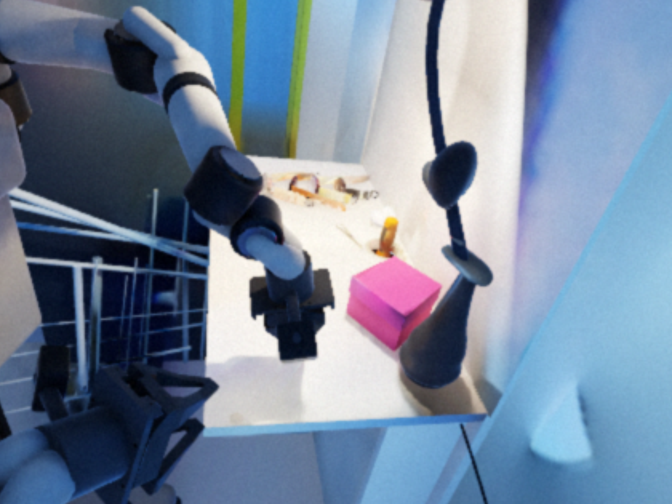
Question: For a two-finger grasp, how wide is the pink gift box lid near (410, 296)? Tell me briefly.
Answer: 10.8 centimeters or so.

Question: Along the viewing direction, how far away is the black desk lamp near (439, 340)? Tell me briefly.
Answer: Approximately 62.2 centimeters.

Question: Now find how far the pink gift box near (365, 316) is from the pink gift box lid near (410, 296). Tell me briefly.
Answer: Estimated: 7.6 centimeters.

